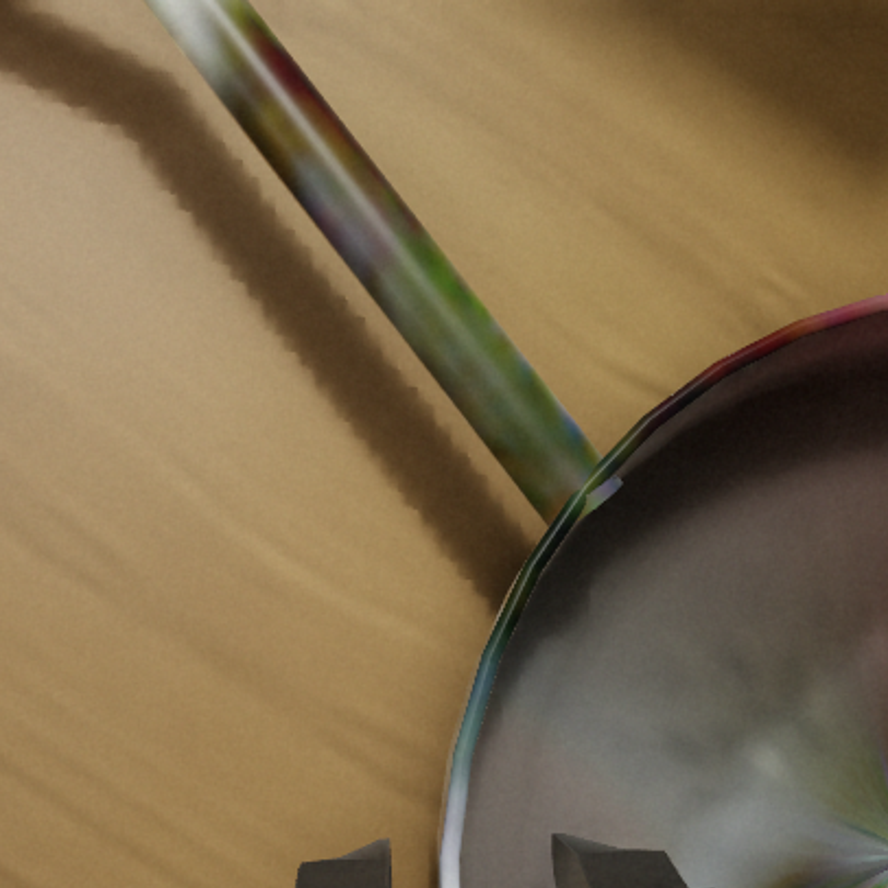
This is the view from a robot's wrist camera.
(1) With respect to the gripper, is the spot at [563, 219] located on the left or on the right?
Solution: Right.
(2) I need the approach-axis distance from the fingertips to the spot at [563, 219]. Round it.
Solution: 5 cm.
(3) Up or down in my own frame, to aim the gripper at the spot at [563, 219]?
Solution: Up.
